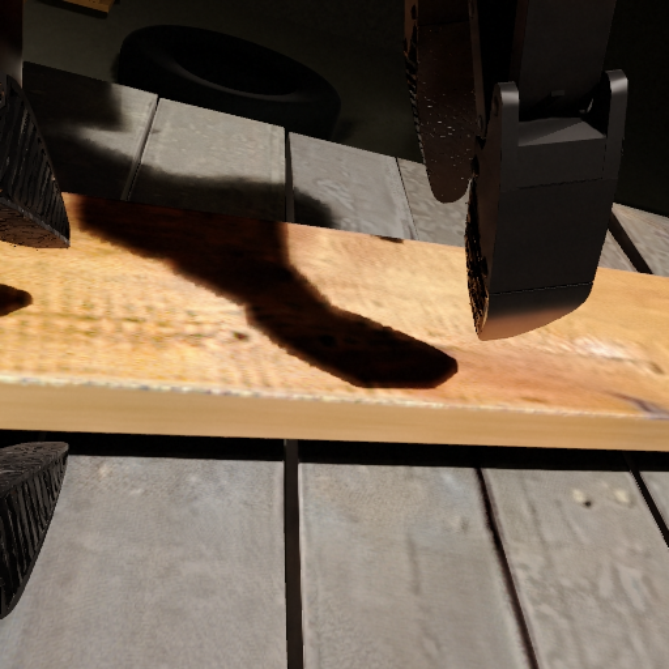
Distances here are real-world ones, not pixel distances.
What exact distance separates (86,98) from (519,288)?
1.076ft

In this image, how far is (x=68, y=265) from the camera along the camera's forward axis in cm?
23.5

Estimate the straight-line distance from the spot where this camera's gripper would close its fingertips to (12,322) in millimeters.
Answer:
22

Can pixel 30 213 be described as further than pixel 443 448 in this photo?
No

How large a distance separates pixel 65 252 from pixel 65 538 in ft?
0.304

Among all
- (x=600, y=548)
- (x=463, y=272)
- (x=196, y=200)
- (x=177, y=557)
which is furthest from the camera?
(x=196, y=200)

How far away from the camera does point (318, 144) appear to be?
0.469 m

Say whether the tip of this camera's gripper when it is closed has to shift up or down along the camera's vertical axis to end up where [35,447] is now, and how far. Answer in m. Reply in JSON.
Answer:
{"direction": "down", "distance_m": 0.026}

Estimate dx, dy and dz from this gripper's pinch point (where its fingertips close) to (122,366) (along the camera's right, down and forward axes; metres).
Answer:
(0.015, 0.006, 0.010)

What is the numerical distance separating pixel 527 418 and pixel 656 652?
0.283 feet

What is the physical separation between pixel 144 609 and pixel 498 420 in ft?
0.414

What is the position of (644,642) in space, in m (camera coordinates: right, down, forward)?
(0.103, 0.102, 0.240)

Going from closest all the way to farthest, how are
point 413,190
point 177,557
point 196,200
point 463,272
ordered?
point 177,557 → point 463,272 → point 196,200 → point 413,190

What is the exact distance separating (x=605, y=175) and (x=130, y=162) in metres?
0.279

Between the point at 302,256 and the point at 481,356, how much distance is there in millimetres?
78

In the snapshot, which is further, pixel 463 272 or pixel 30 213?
pixel 463 272

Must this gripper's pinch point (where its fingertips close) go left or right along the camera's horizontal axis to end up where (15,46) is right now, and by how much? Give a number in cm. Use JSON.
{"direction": "left", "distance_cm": 7.3}

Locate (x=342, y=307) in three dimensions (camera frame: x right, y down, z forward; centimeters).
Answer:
(0.3, -1.0, 26.0)

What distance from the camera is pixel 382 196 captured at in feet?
1.435

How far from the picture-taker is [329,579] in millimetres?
222

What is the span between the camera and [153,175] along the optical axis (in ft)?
1.226

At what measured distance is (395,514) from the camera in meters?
0.250

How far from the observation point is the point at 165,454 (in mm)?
239

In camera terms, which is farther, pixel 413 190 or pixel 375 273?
pixel 413 190

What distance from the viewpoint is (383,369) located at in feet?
0.783

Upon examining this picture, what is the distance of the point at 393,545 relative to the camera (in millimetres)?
240

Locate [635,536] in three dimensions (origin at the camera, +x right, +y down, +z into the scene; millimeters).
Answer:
(115, 77, 277)
